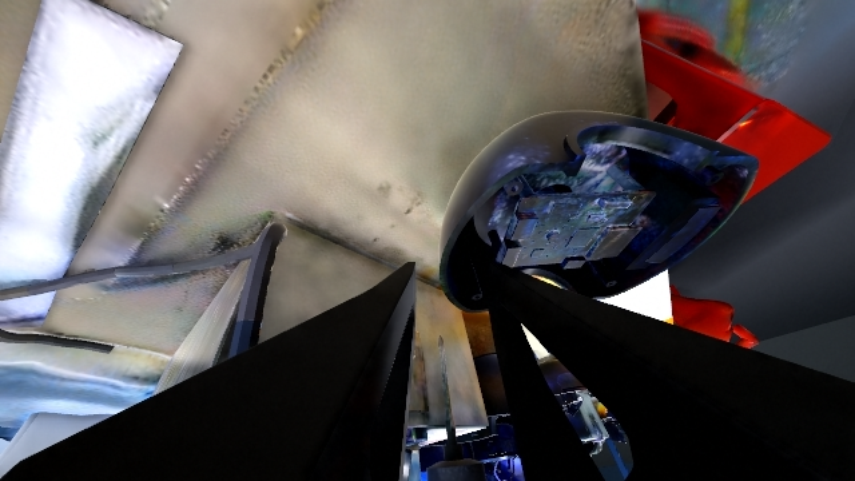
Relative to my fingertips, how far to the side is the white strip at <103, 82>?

left: 10.0 cm

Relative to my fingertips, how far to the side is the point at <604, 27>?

right: 4.7 cm

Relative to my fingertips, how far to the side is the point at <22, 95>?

left: 12.2 cm

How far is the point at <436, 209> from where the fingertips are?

4.7 cm

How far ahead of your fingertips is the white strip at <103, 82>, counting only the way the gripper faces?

1.1 cm

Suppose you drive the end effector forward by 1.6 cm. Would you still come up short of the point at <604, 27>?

yep

